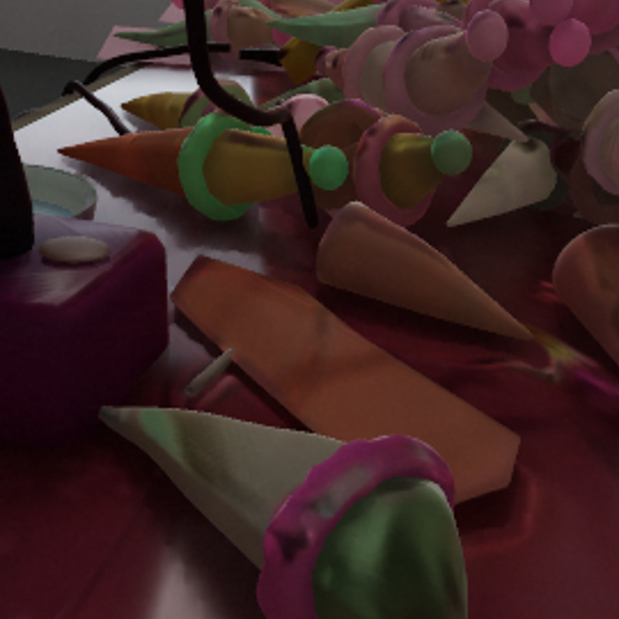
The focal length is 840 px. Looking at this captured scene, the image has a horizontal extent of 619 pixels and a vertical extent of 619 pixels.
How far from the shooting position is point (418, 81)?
0.993 ft

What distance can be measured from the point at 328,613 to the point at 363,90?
0.280m

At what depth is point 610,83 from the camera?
33.4 cm

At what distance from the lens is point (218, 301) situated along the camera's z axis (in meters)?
0.249

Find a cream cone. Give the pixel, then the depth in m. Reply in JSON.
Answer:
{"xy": [386, 553], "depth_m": 0.122}

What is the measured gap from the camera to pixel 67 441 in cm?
18.7

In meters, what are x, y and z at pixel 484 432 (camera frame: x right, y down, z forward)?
(0.042, 0.029, 0.194)

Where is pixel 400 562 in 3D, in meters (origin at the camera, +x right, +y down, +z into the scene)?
(0.014, 0.038, 0.121)

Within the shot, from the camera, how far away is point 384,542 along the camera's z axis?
0.123 m

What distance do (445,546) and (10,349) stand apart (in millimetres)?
101

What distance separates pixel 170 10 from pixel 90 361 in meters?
0.564

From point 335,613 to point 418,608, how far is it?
0.013 meters

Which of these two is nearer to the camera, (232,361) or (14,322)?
(14,322)

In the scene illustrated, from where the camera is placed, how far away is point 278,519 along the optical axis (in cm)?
12.8

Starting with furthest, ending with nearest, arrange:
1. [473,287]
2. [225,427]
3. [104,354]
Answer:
[473,287] > [104,354] > [225,427]

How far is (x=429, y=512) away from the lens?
0.129 meters

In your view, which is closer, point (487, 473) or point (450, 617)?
point (450, 617)

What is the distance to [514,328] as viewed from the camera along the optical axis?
24.2 centimetres
